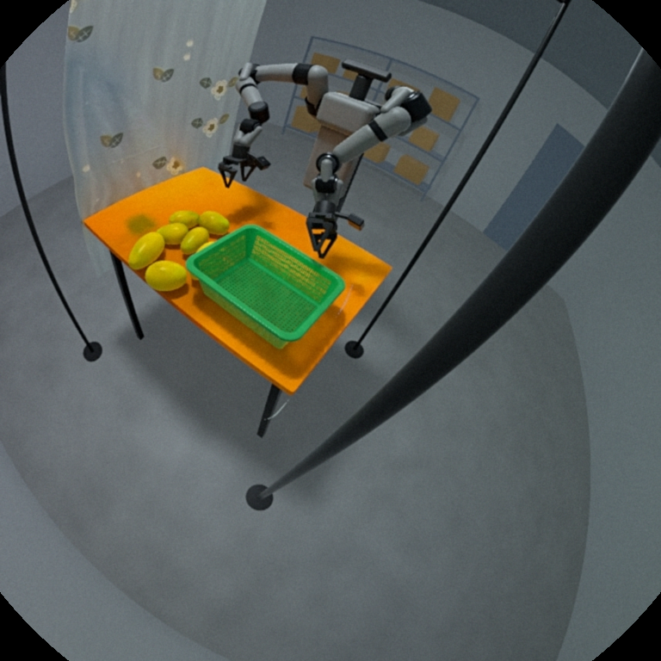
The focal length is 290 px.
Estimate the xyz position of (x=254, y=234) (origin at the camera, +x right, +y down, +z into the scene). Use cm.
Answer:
(-21.7, -27.4, 78.0)

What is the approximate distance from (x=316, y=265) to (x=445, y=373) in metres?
0.64

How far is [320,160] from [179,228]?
449mm

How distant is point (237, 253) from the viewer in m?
0.78

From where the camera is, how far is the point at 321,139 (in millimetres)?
914

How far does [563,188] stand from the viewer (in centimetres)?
7.2

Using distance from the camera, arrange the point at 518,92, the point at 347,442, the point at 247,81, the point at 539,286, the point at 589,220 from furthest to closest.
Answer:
the point at 247,81, the point at 518,92, the point at 347,442, the point at 539,286, the point at 589,220

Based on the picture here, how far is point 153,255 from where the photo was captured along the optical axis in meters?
0.68

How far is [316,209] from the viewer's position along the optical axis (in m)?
0.73

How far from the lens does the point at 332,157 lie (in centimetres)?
66.4

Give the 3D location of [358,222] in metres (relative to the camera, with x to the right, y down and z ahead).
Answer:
(0.072, -0.279, 0.712)

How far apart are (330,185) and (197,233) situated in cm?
39.9

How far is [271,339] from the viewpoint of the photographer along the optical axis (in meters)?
0.66

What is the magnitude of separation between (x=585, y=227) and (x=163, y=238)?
2.914ft

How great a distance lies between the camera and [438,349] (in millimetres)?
142

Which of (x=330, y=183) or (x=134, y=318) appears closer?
(x=330, y=183)

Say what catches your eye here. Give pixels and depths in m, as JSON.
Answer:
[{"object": "yellow fruit", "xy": [163, 276], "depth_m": 0.622}, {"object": "green plastic basket", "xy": [286, 336], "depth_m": 0.583}]

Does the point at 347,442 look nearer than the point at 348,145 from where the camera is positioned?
Yes
